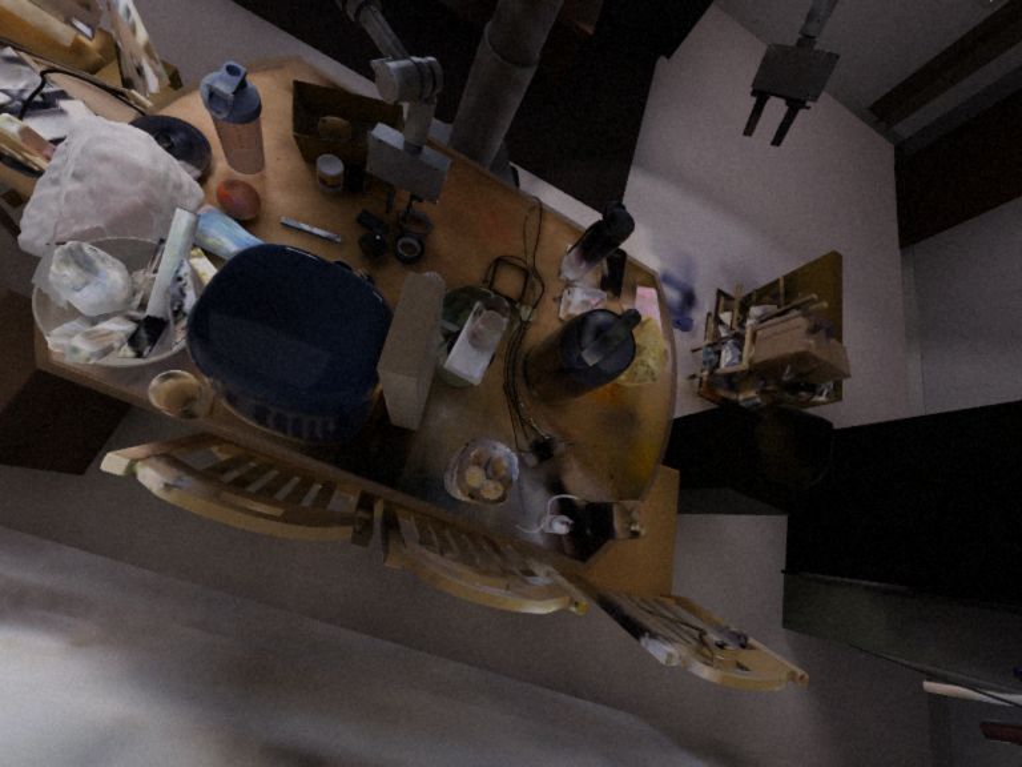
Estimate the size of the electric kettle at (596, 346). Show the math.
Real size ≈ 28.2 cm
Opposite edges: (529, 387), (641, 320)
Size in pixels = √((641 − 529)² + (387 − 320)²) = 131 px
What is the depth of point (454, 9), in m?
2.042
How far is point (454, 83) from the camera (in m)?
2.122
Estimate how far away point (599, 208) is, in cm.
227.1
